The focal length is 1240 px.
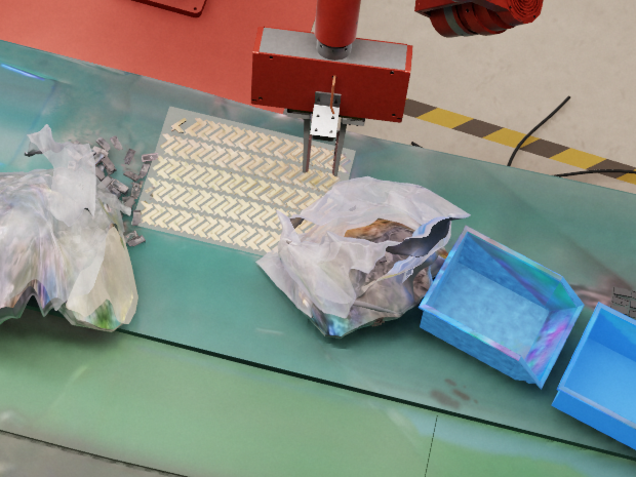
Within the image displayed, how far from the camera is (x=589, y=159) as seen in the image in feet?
8.133

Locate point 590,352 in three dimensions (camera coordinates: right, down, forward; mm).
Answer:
(332, 139, 1516)

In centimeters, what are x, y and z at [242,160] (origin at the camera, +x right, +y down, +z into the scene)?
(-9.7, -10.0, 159.2)

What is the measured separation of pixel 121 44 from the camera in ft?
7.229

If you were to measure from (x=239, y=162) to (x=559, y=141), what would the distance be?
1.078 meters

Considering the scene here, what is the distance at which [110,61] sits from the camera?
7.175 feet

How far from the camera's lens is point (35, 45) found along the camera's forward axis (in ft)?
7.180

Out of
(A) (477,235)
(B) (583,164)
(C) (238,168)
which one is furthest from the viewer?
(B) (583,164)

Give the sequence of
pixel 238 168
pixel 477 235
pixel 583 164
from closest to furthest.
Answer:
pixel 477 235
pixel 238 168
pixel 583 164

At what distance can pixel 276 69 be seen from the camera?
128.8 cm

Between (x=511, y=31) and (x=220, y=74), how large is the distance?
28.27 inches

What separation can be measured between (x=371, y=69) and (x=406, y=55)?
0.042m

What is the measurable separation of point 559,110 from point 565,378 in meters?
1.200

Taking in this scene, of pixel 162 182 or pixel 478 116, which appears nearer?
pixel 162 182

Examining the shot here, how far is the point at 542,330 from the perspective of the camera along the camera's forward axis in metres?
1.519

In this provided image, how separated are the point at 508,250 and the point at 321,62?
1.189ft

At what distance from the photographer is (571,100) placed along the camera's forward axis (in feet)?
8.323

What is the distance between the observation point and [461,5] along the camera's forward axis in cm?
139.4

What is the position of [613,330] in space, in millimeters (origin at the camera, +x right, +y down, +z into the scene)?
(353, 110, 1483)

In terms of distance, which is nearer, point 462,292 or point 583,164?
point 462,292

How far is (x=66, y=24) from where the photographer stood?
221.3 centimetres

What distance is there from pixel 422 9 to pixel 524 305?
388mm
